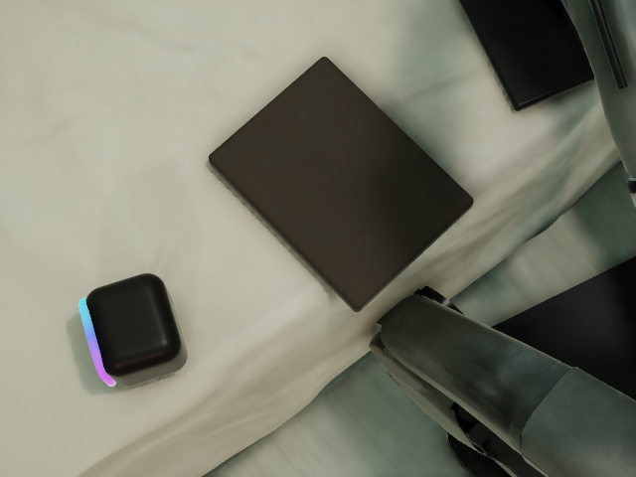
1. Estimate the camera's range to the dark brown rectangular slab seen at (322, 192). Answer in mm.
1127
2. Between the dark brown rectangular slab seen at (322, 192) and the small speaker seen at (129, 327), how far is it, in mm?
219
3. What distance is there between the point at (548, 165) and the point at (583, 364), in mm?
406
